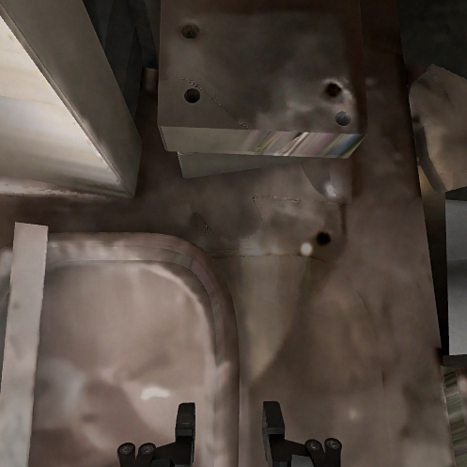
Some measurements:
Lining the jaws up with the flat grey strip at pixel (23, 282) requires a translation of 4.1 in to the left and 2.4 in up.
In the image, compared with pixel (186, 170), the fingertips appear lower.
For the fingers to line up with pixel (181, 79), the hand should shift 0.9 in to the left.
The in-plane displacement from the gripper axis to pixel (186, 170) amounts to 1.0 in to the left and 4.4 in up.
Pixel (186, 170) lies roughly 6.0 in from the fingertips.
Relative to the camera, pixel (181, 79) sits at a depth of 8.2 in.
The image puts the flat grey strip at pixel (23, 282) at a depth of 7.9 in.
